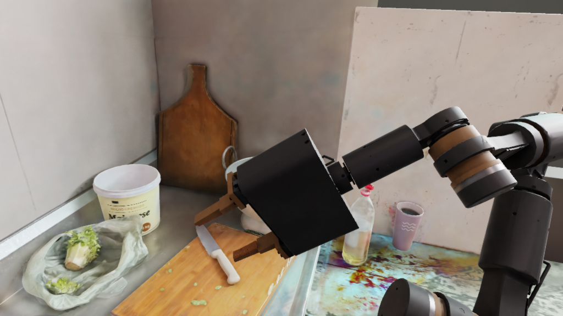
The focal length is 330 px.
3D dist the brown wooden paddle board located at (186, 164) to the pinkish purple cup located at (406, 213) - 813 millimeters
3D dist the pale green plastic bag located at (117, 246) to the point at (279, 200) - 785 millimeters
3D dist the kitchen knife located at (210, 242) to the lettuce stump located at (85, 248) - 322 millimeters
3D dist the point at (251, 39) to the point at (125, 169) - 594 millimeters
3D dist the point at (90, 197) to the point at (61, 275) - 242 millimeters
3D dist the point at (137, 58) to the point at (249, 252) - 948 millimeters
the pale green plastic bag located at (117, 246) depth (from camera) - 944 millimeters
